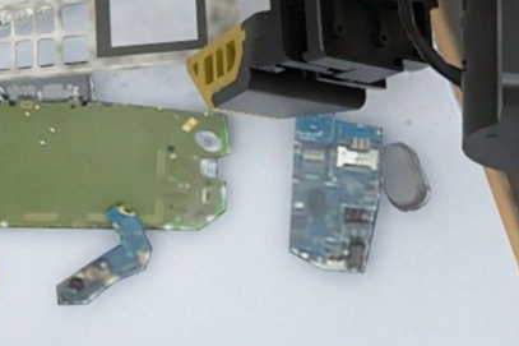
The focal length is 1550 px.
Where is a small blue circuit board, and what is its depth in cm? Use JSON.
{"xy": [78, 287], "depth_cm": 65.6}
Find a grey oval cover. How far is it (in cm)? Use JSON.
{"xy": [398, 170], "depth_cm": 66.0}
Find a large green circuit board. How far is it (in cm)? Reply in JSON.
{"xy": [117, 156], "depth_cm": 66.5}
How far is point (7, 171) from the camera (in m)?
0.667
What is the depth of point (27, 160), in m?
0.667
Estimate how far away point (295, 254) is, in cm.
65.3
